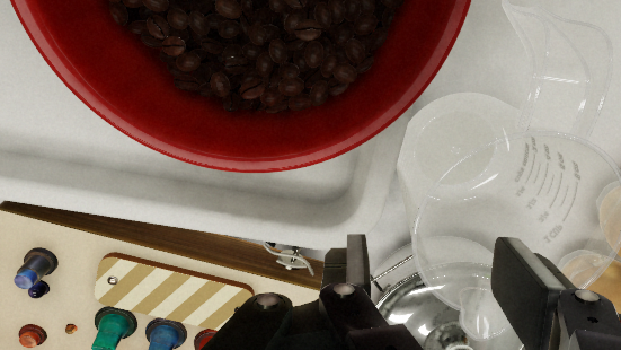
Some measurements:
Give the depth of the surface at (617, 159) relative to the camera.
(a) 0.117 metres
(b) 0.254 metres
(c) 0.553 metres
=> b
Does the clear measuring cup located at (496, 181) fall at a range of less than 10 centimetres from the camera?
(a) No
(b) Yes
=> a
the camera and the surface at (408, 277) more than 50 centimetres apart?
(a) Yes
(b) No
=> b
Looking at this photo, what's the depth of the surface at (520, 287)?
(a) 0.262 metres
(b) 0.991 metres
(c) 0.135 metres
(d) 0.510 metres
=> c
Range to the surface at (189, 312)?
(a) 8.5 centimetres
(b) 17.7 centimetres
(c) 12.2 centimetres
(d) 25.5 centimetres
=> d
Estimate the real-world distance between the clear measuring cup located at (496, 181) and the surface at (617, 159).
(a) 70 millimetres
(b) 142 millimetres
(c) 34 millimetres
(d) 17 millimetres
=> a
